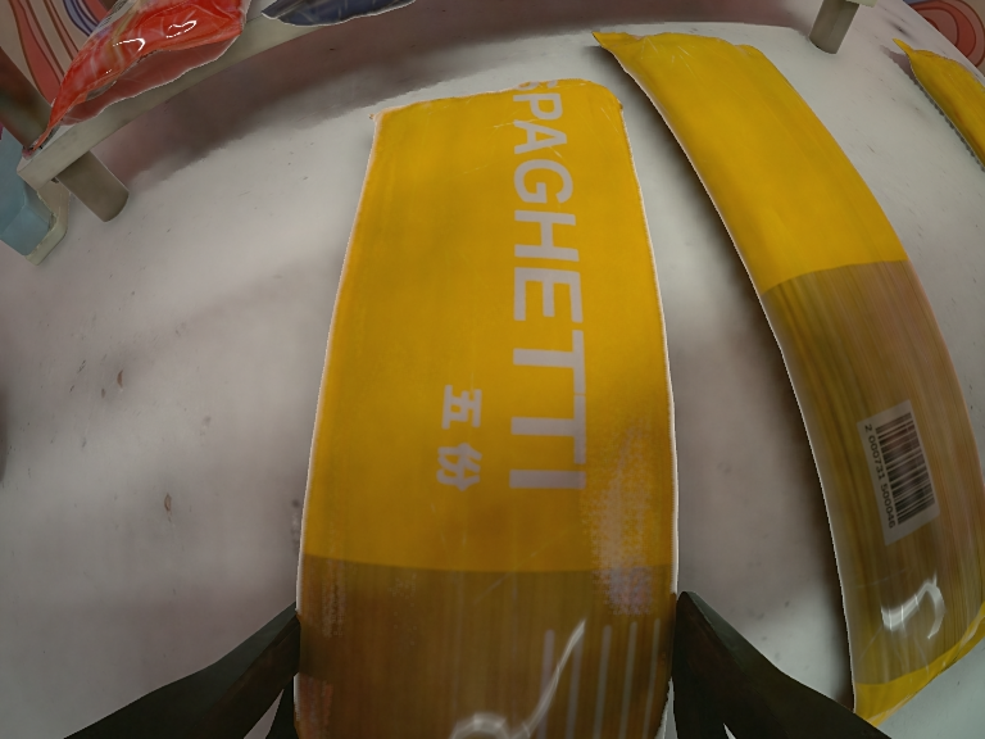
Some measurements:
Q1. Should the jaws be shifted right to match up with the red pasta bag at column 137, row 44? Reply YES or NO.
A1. NO

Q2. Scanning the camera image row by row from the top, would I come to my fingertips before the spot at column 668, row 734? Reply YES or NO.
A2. YES

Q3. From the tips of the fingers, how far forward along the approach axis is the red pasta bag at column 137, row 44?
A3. 5 cm

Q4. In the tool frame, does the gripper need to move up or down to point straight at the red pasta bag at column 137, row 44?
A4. up

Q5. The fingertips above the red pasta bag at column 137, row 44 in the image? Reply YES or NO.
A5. NO

